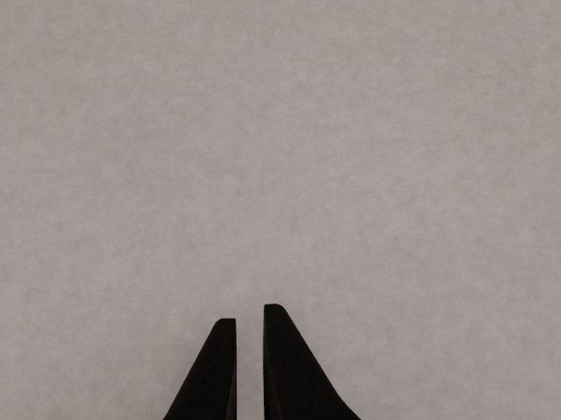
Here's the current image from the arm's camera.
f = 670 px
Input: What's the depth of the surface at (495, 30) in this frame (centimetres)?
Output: 16.8 cm.
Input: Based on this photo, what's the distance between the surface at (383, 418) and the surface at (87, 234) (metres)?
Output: 0.075 m.
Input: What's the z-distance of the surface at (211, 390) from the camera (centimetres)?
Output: 8.9 cm.
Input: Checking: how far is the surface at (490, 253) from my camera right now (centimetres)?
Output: 15.0 cm.
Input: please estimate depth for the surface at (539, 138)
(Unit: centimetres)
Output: 15.9 cm.
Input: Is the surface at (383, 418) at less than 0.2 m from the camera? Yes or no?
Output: Yes.
